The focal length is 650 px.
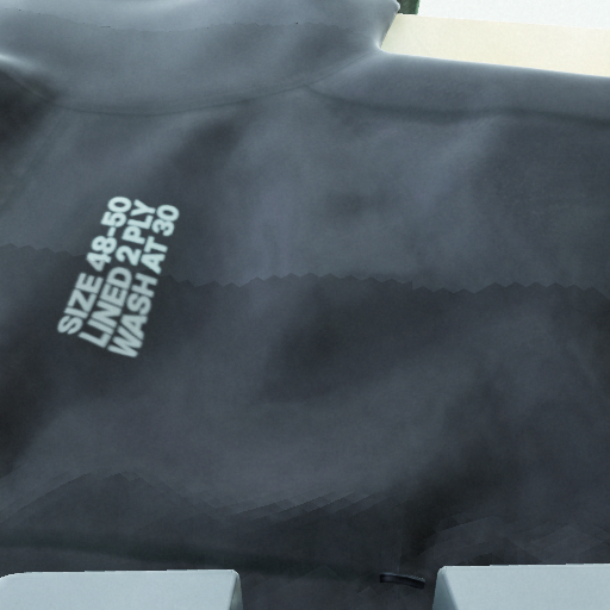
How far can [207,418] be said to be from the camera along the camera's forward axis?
0.631 feet

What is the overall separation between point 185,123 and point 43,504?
13.9 centimetres

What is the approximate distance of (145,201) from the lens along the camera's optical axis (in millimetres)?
220

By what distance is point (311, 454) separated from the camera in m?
0.18

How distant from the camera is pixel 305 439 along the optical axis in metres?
0.19

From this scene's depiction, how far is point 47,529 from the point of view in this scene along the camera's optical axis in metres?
0.17

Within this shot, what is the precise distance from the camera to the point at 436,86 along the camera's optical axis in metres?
0.23

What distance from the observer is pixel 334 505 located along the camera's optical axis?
17.1cm

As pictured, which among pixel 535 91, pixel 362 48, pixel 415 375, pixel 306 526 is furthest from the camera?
pixel 362 48

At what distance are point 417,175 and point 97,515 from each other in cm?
14.4

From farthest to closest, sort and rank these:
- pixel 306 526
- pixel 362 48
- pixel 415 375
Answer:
pixel 362 48, pixel 415 375, pixel 306 526

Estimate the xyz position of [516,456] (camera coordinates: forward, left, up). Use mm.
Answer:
(182, -59, -43)

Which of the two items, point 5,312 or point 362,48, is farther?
point 362,48

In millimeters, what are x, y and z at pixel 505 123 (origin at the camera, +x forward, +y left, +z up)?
(212, -66, 60)

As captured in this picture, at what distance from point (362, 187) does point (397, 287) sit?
0.04 m

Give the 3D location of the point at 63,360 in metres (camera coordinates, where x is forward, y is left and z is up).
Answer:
(0.195, 0.073, -0.017)

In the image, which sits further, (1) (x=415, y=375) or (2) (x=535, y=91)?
(2) (x=535, y=91)

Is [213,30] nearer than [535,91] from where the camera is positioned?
No

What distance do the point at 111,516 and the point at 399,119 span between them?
0.528ft

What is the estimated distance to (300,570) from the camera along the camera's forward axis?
0.17 m

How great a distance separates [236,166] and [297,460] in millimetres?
110

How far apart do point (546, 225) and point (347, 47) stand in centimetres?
11.7

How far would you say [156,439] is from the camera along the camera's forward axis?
0.19 metres
